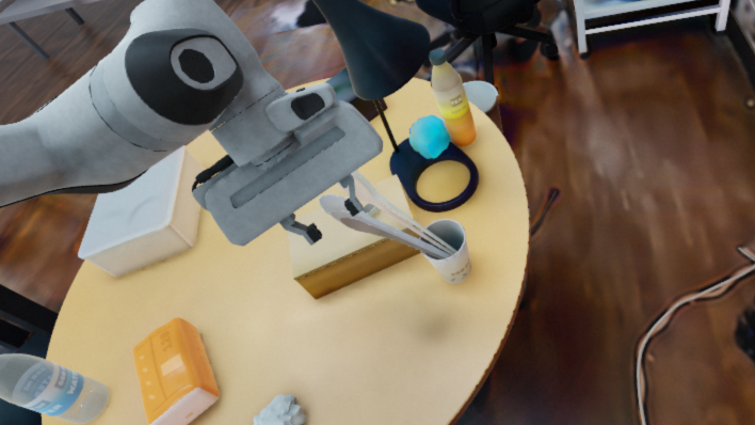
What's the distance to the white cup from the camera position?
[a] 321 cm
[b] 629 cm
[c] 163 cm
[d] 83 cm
d
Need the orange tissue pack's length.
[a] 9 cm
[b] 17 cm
b
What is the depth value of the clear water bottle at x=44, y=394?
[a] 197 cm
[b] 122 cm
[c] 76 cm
c
